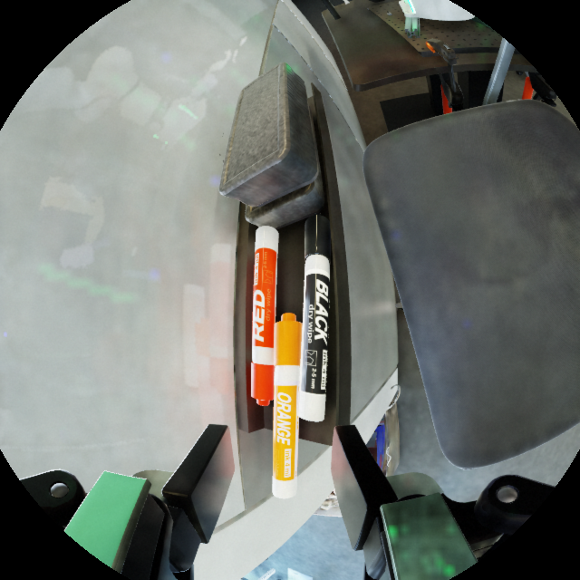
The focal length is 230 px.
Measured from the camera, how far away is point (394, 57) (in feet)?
0.764

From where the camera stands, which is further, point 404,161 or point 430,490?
point 404,161

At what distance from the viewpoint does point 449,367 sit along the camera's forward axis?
0.651ft

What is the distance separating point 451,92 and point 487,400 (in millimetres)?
471

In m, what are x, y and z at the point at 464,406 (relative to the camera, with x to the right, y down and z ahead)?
(0.189, 0.126, 0.173)

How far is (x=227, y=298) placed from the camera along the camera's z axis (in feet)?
0.511

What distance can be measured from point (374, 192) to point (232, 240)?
229mm

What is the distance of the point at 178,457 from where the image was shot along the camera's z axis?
100 millimetres

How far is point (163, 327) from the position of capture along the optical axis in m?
0.112

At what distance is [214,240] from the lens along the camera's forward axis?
15.0 centimetres

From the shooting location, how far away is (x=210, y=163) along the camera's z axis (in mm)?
151

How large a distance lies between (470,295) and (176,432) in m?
0.291

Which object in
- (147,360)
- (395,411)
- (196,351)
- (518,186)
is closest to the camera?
(147,360)

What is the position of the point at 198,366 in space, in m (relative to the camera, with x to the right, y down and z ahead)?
(-0.056, 0.047, 0.128)

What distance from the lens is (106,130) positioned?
7.9 centimetres

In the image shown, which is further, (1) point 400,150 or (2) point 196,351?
(1) point 400,150

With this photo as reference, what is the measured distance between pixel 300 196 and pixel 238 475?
202 mm
